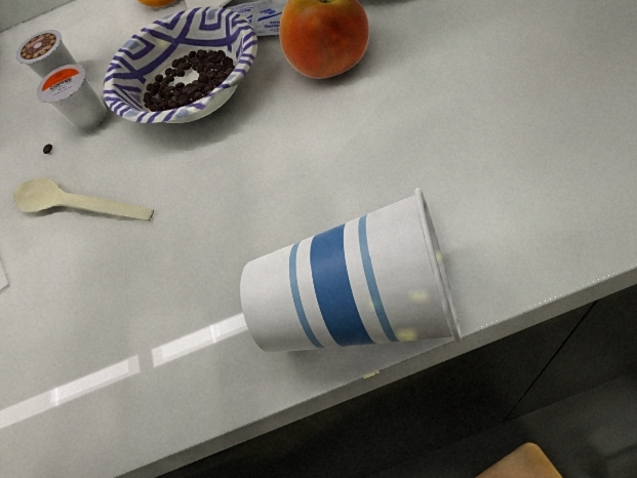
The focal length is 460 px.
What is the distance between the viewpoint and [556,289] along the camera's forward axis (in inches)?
11.22

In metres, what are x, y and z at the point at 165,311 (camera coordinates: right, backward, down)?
(-0.113, -0.342, 0.053)

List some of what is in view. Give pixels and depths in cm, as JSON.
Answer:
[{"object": "coffee pod", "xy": [90, 110], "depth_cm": 45.1}, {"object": "red apple", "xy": [316, 39], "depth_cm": 37.8}, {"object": "blue patterned bowl", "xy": [212, 48], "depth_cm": 47.6}, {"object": "paper cup", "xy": [377, 300], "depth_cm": 23.6}, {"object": "cream spoon", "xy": [27, 197], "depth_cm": 43.2}]

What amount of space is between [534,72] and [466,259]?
0.18m

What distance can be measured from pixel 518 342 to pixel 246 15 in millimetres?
419

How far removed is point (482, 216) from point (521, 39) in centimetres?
18.0

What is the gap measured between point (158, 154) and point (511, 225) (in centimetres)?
30.7

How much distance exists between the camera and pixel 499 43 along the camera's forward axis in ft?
1.30

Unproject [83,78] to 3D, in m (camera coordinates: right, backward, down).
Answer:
(-0.218, -0.432, -0.149)

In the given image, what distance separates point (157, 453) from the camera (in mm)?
293

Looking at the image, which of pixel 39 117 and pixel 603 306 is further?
pixel 39 117

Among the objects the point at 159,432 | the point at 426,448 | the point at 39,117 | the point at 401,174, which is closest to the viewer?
the point at 159,432

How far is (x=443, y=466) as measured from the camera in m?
1.01

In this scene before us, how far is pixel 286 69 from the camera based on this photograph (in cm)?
44.3

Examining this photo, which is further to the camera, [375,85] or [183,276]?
[375,85]

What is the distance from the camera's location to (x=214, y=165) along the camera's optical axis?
40.3 cm

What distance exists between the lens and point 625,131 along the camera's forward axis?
32.7cm

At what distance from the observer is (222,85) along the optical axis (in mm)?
396
